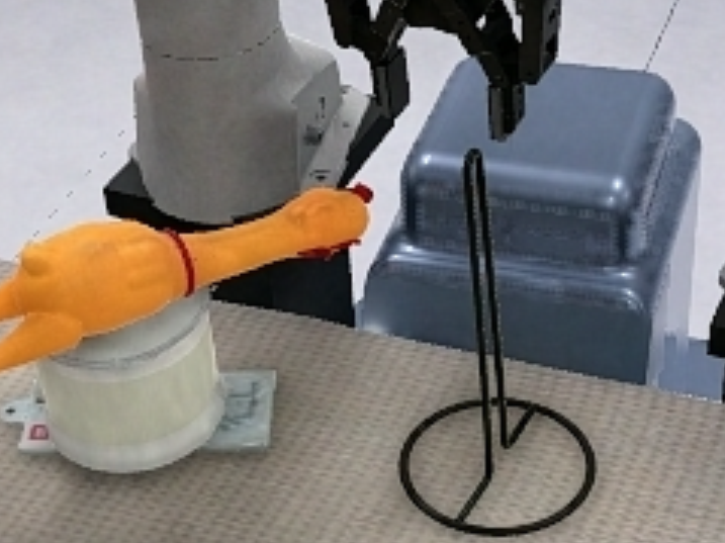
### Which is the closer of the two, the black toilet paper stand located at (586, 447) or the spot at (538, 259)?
The black toilet paper stand located at (586, 447).

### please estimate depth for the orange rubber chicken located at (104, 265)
1.054 meters.

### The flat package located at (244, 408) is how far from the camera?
1.177 meters.

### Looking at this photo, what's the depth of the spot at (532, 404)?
1.166 meters.

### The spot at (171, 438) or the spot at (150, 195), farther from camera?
The spot at (150, 195).

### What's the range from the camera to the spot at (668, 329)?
1.482 meters.

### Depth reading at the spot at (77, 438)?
1.130 meters.

